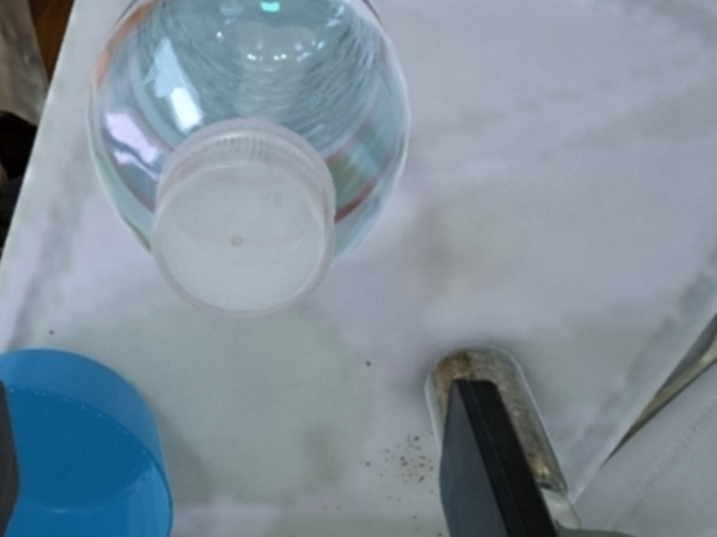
Prompt: please estimate depth for the point at (667, 477)
Round it.
Response: Roughly 51 cm

Prompt: What distance is there between the point at (209, 326) and the point at (361, 447)? Round it.
Response: Roughly 9 cm

Prompt: does the point at (653, 514) sit closer to the lens than the point at (209, 326) does
Response: No

Prompt: Which is more close to camera, the point at (4, 447) or the point at (696, 260)?
Response: The point at (4, 447)

Prompt: distance from camera to the point at (361, 447)? Round it.
Response: Roughly 40 cm

Prompt: What's the depth to the point at (648, 248)? Round it.
Response: Roughly 36 cm

